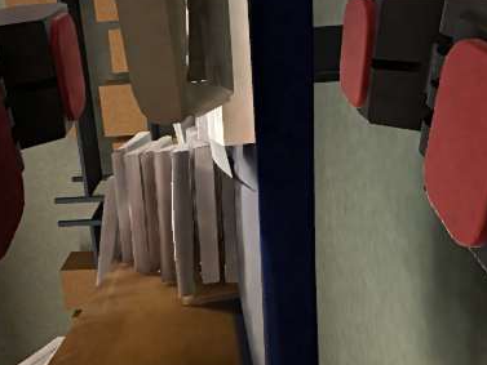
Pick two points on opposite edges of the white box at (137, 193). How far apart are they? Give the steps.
Real size ≈ 13.9 cm
Opposite edges: (134, 264), (140, 147)
Apparent size = √((140 − 134)² + (264 − 147)²) = 117 px
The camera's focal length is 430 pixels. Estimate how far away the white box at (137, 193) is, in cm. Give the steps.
Distance from the camera = focal length × real size / apparent size = 430 × 13.9 / 117 = 51.1 cm
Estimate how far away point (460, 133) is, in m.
0.077
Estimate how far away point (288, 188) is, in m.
0.231
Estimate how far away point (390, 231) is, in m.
1.862
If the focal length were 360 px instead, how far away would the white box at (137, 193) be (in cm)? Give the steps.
Distance from the camera = focal length × real size / apparent size = 360 × 13.9 / 117 = 42.8 cm
